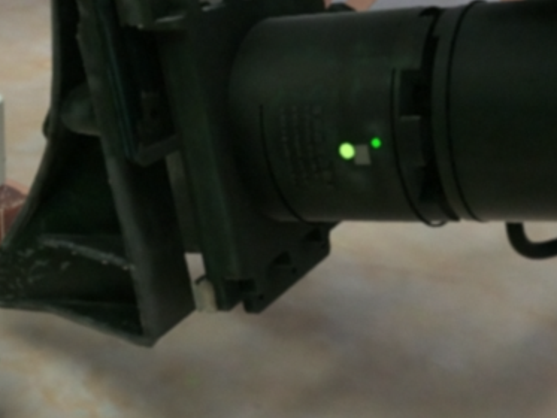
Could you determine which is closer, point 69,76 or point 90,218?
point 69,76

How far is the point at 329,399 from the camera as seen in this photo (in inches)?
12.25

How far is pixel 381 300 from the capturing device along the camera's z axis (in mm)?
367

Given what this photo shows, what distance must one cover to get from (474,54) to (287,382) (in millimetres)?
141

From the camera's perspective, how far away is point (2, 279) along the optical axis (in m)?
0.314

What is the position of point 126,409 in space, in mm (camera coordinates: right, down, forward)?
(-46, 61, 299)

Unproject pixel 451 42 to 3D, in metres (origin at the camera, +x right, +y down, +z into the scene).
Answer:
(0.041, -0.040, 0.224)

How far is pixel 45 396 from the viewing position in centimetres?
30.1

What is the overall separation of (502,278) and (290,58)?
18.3 cm

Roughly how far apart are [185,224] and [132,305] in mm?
54

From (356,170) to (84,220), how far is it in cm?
9.1

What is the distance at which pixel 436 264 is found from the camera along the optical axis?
39.6 centimetres

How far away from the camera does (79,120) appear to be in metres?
0.256

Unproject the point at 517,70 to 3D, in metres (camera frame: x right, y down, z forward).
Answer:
(0.055, -0.032, 0.214)

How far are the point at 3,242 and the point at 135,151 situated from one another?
81 millimetres

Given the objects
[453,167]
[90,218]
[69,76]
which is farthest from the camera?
[90,218]

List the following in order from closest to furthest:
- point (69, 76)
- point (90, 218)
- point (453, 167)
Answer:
point (453, 167)
point (69, 76)
point (90, 218)

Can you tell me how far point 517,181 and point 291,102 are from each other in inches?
2.41

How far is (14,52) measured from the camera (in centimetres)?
56.6

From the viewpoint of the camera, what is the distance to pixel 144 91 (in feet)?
0.817

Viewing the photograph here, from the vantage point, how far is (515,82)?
0.700ft
